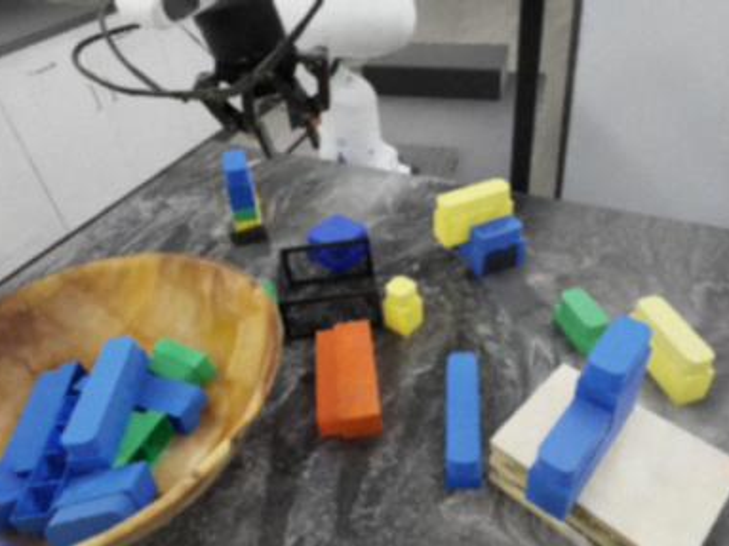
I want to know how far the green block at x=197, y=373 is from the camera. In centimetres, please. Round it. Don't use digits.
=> Sixty centimetres.
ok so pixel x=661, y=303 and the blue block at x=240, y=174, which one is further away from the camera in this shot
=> The blue block at x=240, y=174.
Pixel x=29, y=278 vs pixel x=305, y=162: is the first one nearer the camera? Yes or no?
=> Yes.
